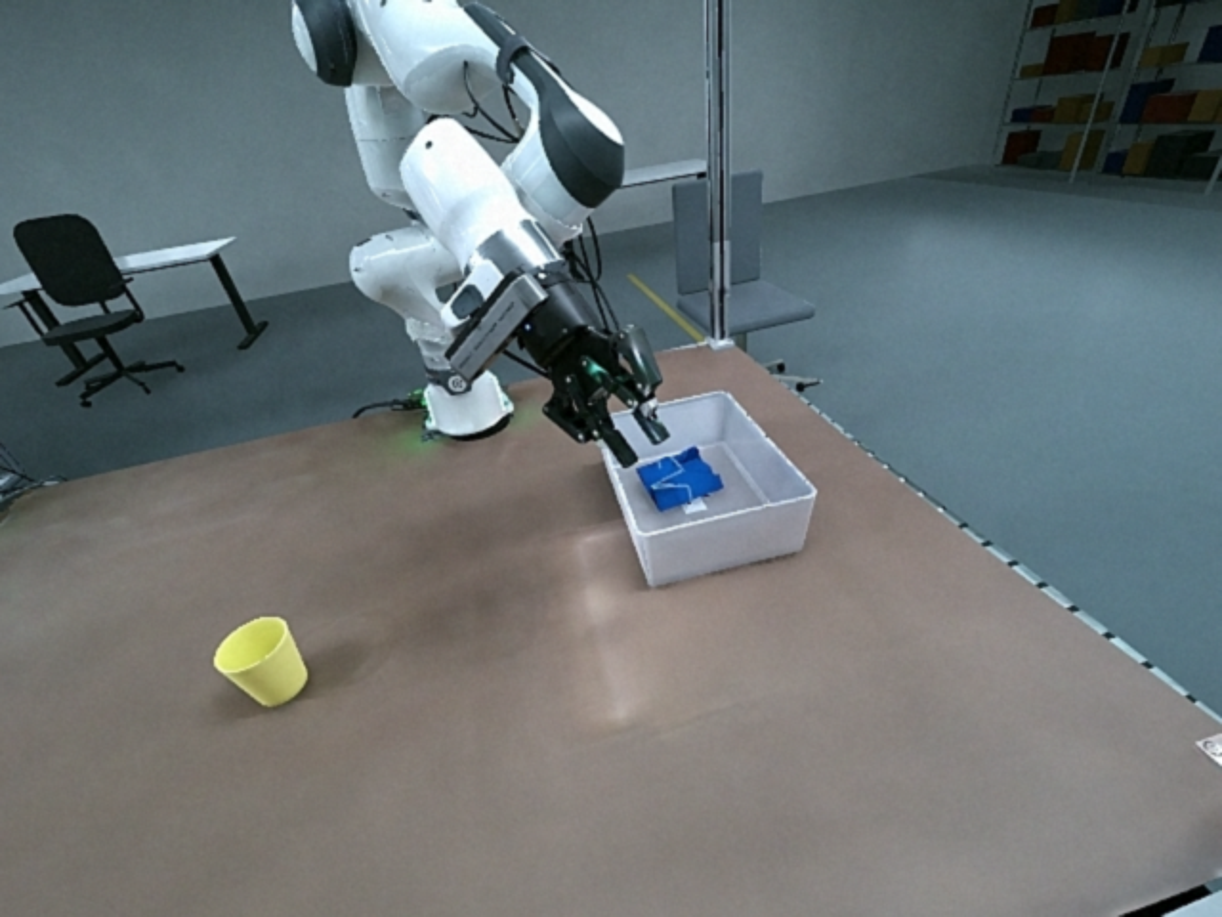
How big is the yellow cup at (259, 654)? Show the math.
Real size ≈ 10.4 cm
Edges: (236, 630), (297, 692)
Apparent size = sqrt((297 - 236)^2 + (692 - 630)^2) = 87 px
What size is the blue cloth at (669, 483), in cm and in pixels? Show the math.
Real size ≈ 11.2 cm
Edges: (647, 492), (709, 468)
Apparent size = sqrt((709 - 647)^2 + (492 - 468)^2) = 66 px
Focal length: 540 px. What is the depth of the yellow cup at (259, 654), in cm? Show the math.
Depth = focal length * real size / apparent size = 540 * 10.4 / 87 = 64.6 cm
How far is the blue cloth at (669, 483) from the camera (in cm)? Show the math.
Depth = focal length * real size / apparent size = 540 * 11.2 / 66 = 91.6 cm
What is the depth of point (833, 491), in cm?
84.8
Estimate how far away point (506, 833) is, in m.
0.502
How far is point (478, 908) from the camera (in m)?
0.457
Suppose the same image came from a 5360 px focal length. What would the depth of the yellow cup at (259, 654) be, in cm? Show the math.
Depth = focal length * real size / apparent size = 5360 * 10.4 / 87 = 640.7 cm
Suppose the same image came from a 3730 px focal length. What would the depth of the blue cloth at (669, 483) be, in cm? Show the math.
Depth = focal length * real size / apparent size = 3730 * 11.2 / 66 = 633.0 cm
